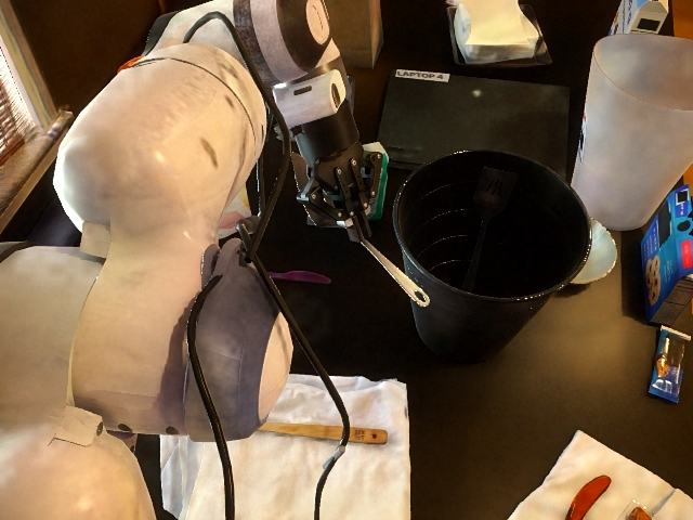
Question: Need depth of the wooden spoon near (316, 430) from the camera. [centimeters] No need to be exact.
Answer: The camera is separated from the wooden spoon near (316, 430) by 102 centimetres.

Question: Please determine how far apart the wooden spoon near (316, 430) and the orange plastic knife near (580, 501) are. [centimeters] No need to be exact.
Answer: The 3D distance between the wooden spoon near (316, 430) and the orange plastic knife near (580, 501) comes to 39 centimetres.

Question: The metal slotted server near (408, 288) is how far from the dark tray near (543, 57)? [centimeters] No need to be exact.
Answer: The distance separating the dark tray near (543, 57) and the metal slotted server near (408, 288) is roughly 95 centimetres.

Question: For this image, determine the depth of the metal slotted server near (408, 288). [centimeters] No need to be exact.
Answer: The metal slotted server near (408, 288) has a depth from the camera of 86 centimetres.

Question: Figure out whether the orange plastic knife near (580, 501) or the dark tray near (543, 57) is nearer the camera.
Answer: Between the dark tray near (543, 57) and the orange plastic knife near (580, 501), the one more in the foreground is the orange plastic knife.

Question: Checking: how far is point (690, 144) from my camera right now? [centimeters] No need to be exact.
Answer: Along the camera's viewing axis, point (690, 144) is 109 centimetres out.

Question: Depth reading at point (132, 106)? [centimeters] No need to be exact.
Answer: From where the picture was taken, point (132, 106) is about 39 centimetres away.

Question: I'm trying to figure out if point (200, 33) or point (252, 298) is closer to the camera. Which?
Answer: Between point (200, 33) and point (252, 298), the one that comes first in depth is point (252, 298).

